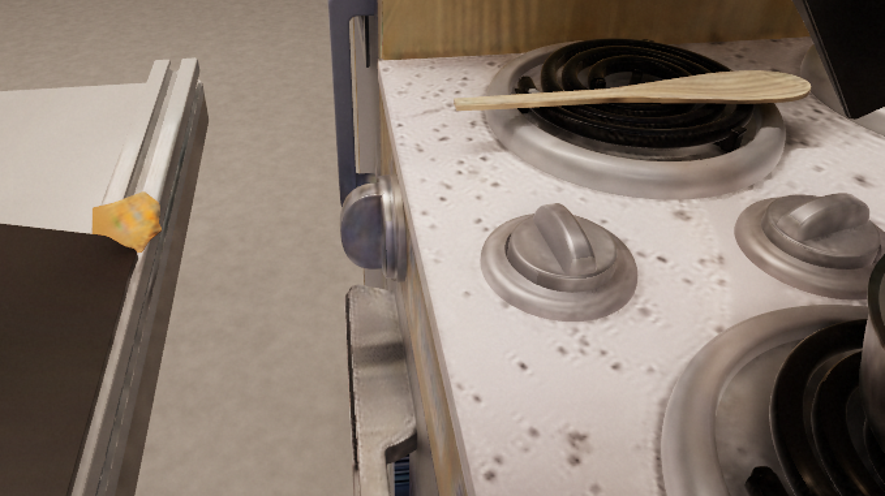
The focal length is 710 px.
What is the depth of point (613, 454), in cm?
19.1
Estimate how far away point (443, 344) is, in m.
0.22
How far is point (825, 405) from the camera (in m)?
0.18
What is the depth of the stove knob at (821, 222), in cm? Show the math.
Physical size ≈ 2.4 cm
Edges: (821, 196), (821, 266)
Apparent size = 266 - 196 = 70 px
Distance = focal length × physical size / apparent size = 710 × 2.4 / 70 = 24.3 cm
